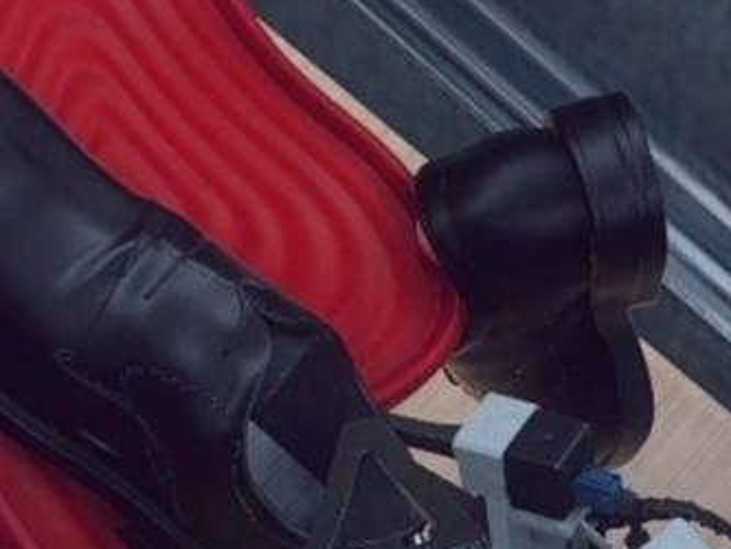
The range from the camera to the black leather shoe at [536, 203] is 232 cm.
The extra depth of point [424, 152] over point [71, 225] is 151 cm.
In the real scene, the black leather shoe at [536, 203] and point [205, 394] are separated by 23 cm, point to point.
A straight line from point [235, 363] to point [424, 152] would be 153 cm long.
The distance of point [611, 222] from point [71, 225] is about 27 cm.
